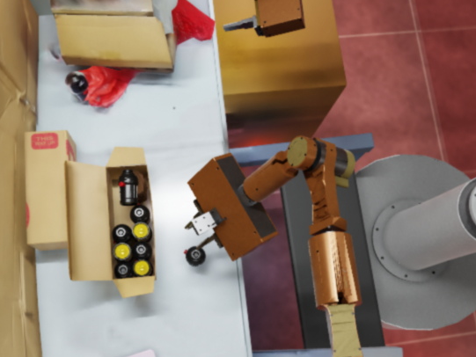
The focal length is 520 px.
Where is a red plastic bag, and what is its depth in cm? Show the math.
Location: (196, 24)
Endpoints: (172, 20), (208, 16)
Size in the image = sqrt((208 - 172)^2 + (20 - 16)^2) = 36 px
Actual size ≈ 8.0 cm
Distance from the camera = focal length * actual size / size in the image = 520 * 8.0 / 36 = 115.6 cm
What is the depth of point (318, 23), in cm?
146.7
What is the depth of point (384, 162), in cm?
160.8
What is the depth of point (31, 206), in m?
0.972
